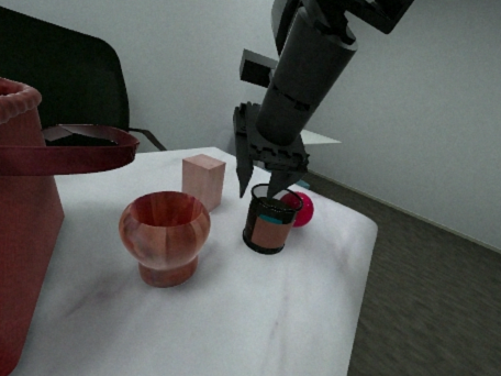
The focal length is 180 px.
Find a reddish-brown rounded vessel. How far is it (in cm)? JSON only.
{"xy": [155, 242], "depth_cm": 17.2}
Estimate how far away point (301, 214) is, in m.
0.36
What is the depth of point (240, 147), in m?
0.23
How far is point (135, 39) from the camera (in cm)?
93.6
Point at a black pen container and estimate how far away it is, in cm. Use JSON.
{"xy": [257, 233], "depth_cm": 29.5}
